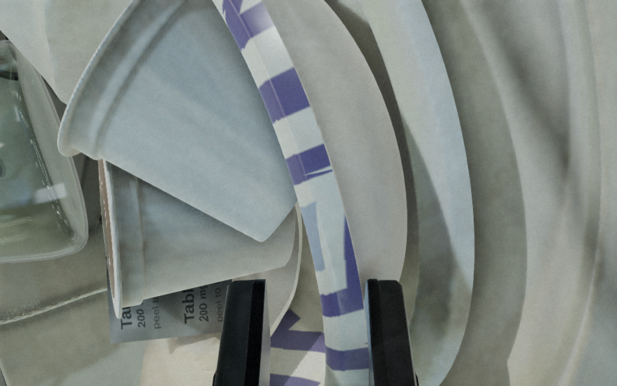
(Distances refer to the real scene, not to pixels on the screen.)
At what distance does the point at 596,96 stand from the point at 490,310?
0.065 metres

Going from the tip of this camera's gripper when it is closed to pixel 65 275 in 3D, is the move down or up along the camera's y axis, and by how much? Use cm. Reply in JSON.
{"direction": "down", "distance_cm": 3.7}

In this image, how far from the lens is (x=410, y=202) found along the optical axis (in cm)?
14.4

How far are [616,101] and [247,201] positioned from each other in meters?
0.072

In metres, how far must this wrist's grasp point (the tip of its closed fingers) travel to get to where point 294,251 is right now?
0.057

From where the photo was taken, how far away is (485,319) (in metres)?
0.137

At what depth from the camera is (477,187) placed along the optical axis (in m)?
0.127

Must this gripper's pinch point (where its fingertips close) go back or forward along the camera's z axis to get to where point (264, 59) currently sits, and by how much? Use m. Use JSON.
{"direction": "back", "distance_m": 0.029}

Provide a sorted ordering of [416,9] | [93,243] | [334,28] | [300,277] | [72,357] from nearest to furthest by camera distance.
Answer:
[416,9] → [334,28] → [300,277] → [72,357] → [93,243]

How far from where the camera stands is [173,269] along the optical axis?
0.511 feet

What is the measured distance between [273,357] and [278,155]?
0.084 metres

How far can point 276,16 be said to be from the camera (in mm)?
118

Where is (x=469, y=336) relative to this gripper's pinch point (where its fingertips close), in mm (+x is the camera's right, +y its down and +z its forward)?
(34, 8, 18)

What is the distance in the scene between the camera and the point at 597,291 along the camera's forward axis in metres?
0.083

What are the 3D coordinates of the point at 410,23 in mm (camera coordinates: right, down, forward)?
(16, -27, 105)

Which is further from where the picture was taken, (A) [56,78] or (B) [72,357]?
(B) [72,357]

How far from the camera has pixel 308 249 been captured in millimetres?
193

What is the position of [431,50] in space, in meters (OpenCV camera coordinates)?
(0.020, -0.023, 0.104)

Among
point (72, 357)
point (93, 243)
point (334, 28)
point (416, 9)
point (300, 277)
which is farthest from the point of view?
point (93, 243)

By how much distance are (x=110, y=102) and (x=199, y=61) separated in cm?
1.8

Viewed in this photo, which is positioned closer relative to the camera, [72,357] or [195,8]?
[195,8]

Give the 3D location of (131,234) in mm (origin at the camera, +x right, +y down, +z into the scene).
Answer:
(-40, 9, 147)

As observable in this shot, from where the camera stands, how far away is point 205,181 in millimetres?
126

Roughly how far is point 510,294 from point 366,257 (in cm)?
3.0

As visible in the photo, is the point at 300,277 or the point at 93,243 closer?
the point at 300,277

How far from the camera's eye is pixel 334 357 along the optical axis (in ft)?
0.361

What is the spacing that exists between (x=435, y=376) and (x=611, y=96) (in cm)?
7.7
